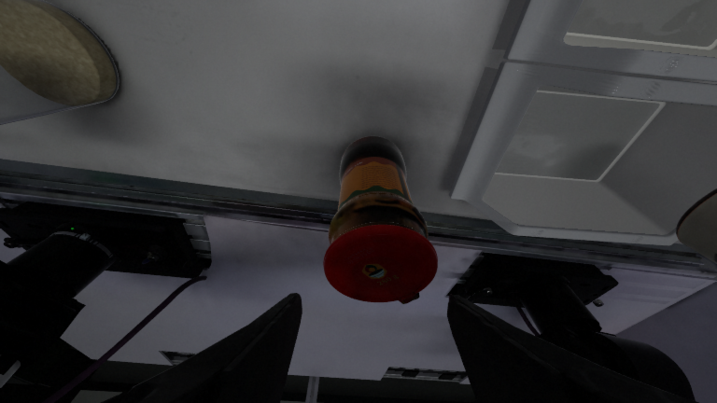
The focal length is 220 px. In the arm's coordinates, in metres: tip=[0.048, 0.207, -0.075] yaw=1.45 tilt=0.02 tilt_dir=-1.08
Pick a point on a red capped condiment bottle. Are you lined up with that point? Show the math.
Red capped condiment bottle: pixel (387, 191)
Spot straight below the gripper: (372, 271)
Gap right in the image ≈ 0.011 m
Gap up in the image ≈ 0.027 m
Image right, in the arm's axes = (cos(yaw), sin(yaw)) = (cos(1.45), sin(1.45)) = (0.121, 0.993)
Image up, in the arm's axes = (-sin(yaw), cos(yaw)) = (-0.993, 0.121)
Move = gap right × image right + gap up × image up = 0.011 × (0.121, 0.993) + 0.027 × (-0.993, 0.121) = (-0.025, 0.014) m
New position = tip + move = (0.048, 0.207) + (-0.025, 0.014) = (0.023, 0.221) m
Length of the move = √((-0.025)² + 0.014²) = 0.029 m
Lined up (within 0.02 m)? 0.029 ≥ 0.02, so no
